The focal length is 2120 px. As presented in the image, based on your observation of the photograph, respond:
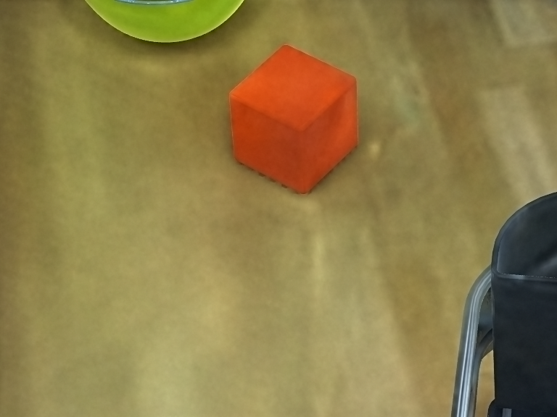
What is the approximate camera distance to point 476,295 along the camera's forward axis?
935mm

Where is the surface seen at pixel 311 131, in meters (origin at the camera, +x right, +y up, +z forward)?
(0.018, 0.041, 1.127)

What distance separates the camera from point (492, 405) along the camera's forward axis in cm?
98.0

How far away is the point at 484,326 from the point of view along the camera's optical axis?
3.210 ft

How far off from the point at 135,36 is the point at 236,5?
0.062 m

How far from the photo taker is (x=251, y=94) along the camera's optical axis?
3.733ft

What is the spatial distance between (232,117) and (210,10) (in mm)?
85

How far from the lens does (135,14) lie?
3.934 ft

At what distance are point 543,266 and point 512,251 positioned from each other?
3.0 cm

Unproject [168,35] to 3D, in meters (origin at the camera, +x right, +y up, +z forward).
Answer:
(-0.063, 0.100, 1.221)

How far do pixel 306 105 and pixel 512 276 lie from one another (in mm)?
265

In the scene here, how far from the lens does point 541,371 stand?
93.8 centimetres

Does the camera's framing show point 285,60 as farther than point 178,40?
No

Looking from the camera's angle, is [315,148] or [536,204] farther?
[315,148]

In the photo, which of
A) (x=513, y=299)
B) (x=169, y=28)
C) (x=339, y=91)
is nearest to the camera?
(x=513, y=299)

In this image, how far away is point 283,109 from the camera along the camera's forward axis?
112.8cm

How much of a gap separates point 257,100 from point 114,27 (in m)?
0.140

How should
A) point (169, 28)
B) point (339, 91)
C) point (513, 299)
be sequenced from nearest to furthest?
point (513, 299) → point (339, 91) → point (169, 28)

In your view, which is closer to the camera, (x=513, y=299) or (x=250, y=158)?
(x=513, y=299)

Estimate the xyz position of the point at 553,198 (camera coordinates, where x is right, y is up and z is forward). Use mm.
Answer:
(120, 5, 926)

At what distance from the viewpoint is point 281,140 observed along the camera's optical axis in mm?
1135

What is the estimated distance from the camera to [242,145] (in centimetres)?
116.1

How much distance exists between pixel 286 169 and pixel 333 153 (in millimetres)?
29
